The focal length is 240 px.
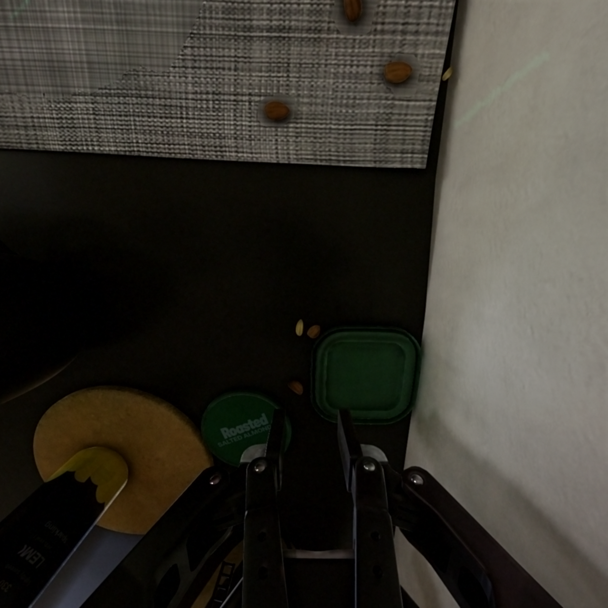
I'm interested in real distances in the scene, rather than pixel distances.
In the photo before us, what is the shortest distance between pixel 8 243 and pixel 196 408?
210 mm

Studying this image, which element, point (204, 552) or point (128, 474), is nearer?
point (204, 552)

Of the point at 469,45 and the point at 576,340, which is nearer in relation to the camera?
the point at 576,340

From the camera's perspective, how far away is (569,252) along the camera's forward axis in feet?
0.30

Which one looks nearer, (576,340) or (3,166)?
(576,340)

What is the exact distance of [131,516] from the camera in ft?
0.86

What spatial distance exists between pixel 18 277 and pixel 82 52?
0.518 ft

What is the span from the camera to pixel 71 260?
20.3cm

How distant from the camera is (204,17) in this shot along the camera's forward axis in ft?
0.52

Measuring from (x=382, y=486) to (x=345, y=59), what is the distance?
246 mm

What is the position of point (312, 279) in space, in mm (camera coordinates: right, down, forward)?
(7, -21, 200)

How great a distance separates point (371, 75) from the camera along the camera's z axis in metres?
0.16

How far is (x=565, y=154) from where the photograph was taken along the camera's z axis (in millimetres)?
93

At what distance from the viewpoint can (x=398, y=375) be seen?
8.54 inches

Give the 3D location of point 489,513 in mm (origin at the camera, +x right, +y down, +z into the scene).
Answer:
(99, 112, 130)

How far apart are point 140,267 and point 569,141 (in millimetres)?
265

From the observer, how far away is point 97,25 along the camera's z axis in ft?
0.53
